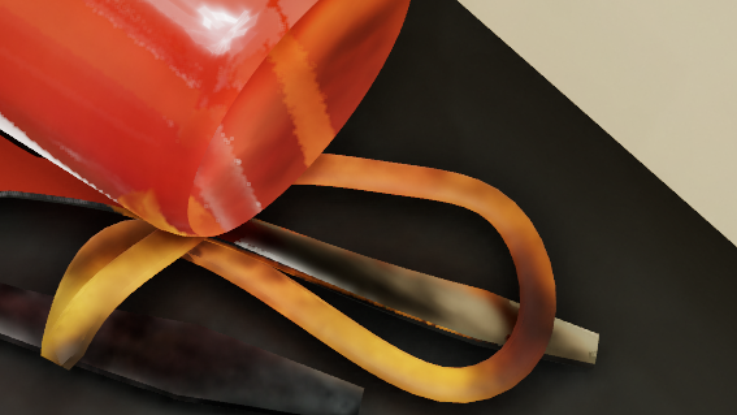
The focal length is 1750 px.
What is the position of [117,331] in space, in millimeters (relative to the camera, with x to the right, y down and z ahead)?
(-33, 16, 232)

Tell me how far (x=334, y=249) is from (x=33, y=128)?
0.049 m

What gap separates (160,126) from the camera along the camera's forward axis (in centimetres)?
20.3

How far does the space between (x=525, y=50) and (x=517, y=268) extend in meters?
0.035

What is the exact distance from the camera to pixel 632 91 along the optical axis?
0.714 ft

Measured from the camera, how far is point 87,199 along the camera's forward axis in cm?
23.5

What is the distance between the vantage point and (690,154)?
21.4 centimetres

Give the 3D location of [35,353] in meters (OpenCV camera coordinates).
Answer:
(-0.044, 0.019, 0.231)

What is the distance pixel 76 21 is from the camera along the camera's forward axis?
0.664 ft

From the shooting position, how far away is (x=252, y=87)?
0.203 meters

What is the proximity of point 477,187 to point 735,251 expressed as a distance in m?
0.044

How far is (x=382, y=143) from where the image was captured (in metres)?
0.264

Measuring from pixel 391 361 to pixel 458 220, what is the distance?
0.031 m

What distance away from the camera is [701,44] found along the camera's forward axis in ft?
0.706
